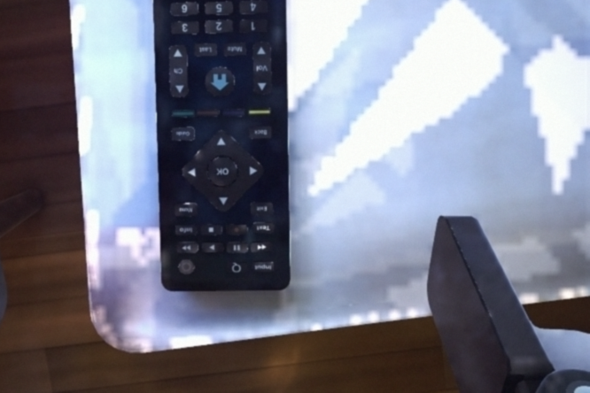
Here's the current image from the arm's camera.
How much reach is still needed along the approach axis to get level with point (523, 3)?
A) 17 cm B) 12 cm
A)

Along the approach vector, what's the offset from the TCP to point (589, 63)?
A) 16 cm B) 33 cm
A)

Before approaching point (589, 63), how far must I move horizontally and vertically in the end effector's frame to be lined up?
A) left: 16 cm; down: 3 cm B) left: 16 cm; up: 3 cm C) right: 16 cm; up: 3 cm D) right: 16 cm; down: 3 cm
D)

